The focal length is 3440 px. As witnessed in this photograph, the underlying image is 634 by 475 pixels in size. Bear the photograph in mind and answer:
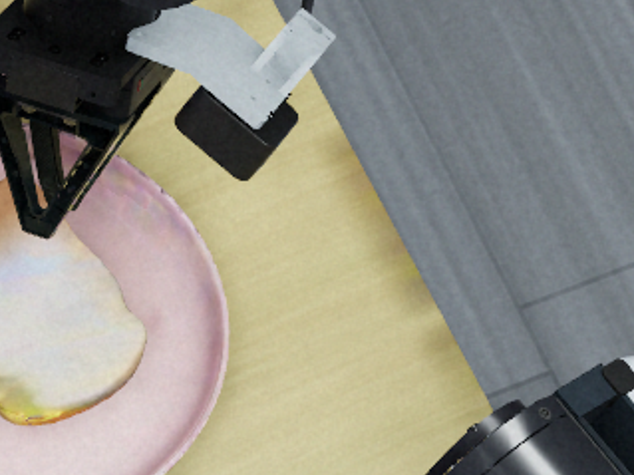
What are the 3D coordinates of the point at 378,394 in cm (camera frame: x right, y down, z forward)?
(3.0, 7.6, 166.3)

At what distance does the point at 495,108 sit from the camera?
8.400ft

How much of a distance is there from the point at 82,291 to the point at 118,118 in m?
0.188

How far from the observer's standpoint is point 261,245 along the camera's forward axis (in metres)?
1.685

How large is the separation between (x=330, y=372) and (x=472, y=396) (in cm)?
7.0

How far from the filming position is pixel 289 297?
5.499ft

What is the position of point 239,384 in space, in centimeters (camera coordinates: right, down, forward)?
(-3.7, 7.1, 165.3)

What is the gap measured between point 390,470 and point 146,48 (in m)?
0.290

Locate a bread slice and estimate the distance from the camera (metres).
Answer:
(74, 344), 1.630 metres

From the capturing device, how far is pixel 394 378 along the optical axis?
1.667 metres

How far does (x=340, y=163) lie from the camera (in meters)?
1.710

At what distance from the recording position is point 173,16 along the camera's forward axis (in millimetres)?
1486

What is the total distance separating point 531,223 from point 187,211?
868mm

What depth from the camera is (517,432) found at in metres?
1.058

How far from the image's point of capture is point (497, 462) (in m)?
1.056
